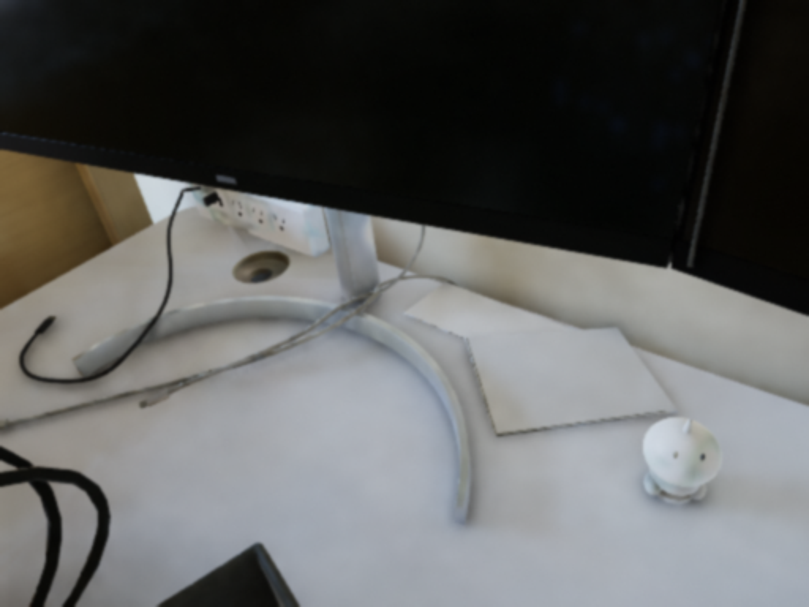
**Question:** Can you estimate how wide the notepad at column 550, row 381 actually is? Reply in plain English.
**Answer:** I'd put it at 142 mm.

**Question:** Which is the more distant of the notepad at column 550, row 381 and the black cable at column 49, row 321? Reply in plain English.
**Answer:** That would be the black cable.

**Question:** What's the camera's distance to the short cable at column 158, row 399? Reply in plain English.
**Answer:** 549 mm, roughly.

